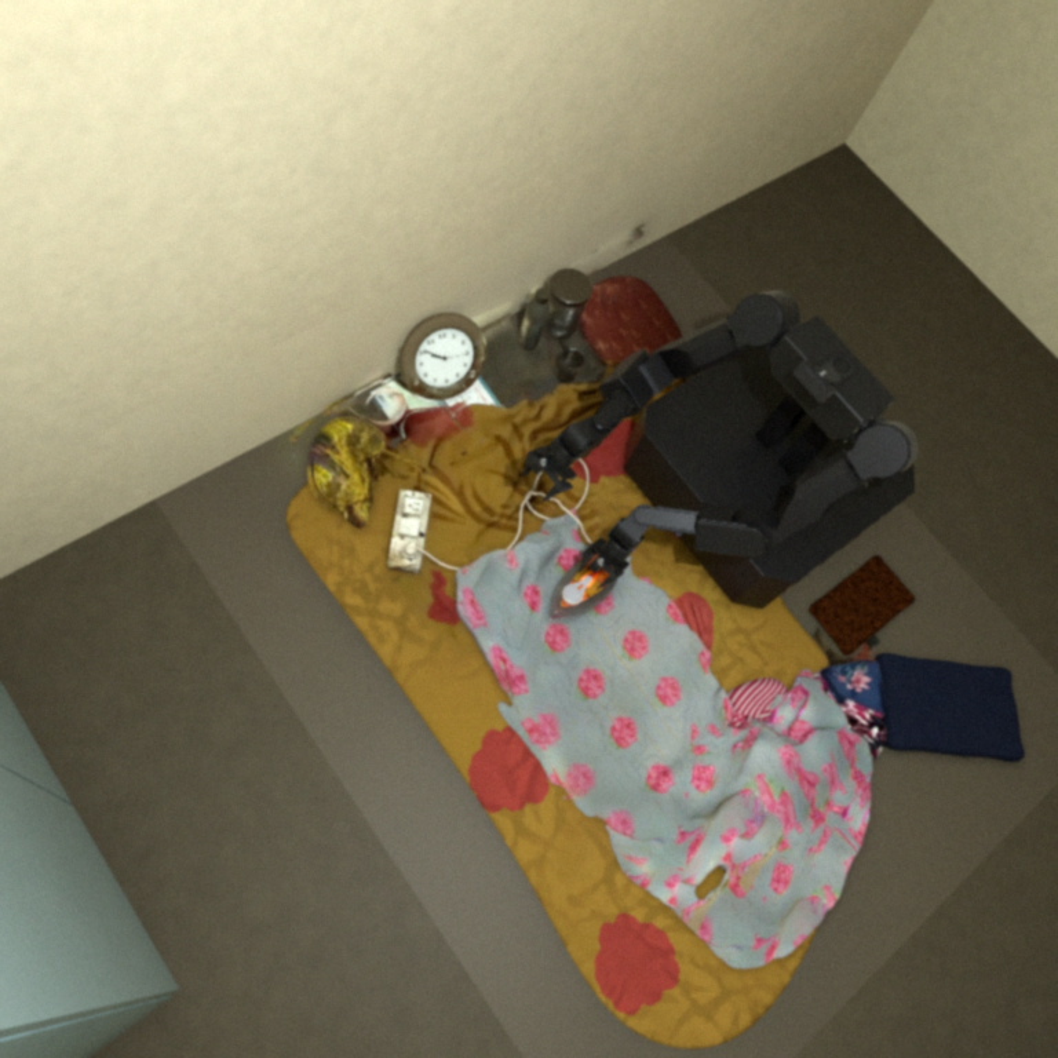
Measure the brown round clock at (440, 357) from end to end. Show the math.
Real span ≈ 25.4 cm
Opposite edges: (410, 389), (475, 323)
Span in the image = √((475 - 410)² + (389 - 323)²) = 93 px
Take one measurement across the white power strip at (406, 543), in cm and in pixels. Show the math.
Real span ≈ 22.1 cm
Opposite edges: (402, 571), (416, 492)
Span in the image = √((416 - 402)² + (571 - 492)²) = 80 px
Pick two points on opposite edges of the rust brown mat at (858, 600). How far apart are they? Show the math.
Real span ≈ 16.9 cm
Opposite edges: (841, 580), (881, 628)
Span in the image = √((881 - 841)² + (628 - 580)²) = 62 px
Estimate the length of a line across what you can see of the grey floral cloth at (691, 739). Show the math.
Real span ≈ 118.8 cm
Opposite edges: (527, 534), (828, 910)
Span in the image = √((828 - 527)² + (910 - 534)²) = 482 px
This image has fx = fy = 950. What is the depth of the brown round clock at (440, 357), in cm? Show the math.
Depth = focal length · real span / span in the image = 950 · 25.4 / 93 = 259.5 cm
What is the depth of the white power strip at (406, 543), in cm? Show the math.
Depth = focal length · real span / span in the image = 950 · 22.1 / 80 = 262.4 cm
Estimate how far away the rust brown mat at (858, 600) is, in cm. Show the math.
Depth = focal length · real span / span in the image = 950 · 16.9 / 62 = 259.0 cm
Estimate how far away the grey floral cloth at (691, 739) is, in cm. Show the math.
Depth = focal length · real span / span in the image = 950 · 118.8 / 482 = 234.1 cm
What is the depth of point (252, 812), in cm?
217.3
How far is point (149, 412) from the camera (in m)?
2.113
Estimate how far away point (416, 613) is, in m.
2.428
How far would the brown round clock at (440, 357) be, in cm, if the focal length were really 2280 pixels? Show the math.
Depth = focal length · real span / span in the image = 2280 · 25.4 / 93 = 622.7 cm
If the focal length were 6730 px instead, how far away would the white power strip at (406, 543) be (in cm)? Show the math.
Depth = focal length · real span / span in the image = 6730 · 22.1 / 80 = 1859.2 cm
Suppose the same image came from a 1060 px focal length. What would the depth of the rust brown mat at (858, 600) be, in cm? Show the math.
Depth = focal length · real span / span in the image = 1060 · 16.9 / 62 = 288.9 cm
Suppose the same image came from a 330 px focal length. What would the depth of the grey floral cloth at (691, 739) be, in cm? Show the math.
Depth = focal length · real span / span in the image = 330 · 118.8 / 482 = 81.3 cm
